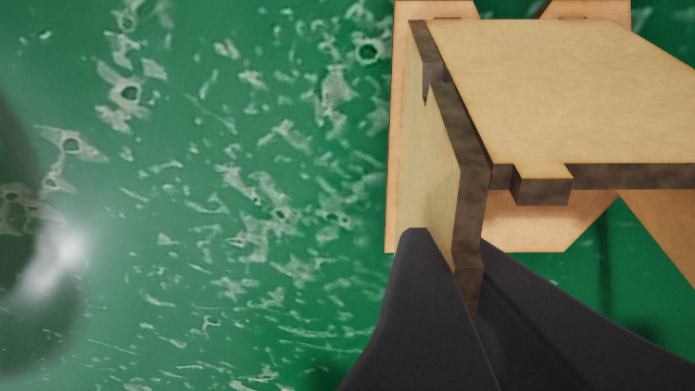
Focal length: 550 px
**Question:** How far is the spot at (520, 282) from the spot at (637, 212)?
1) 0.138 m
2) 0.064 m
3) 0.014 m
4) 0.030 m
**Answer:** 2

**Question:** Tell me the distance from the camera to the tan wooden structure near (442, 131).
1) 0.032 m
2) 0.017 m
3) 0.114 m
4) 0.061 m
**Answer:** 4

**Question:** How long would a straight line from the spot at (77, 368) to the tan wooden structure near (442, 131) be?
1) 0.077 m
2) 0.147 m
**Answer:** 2

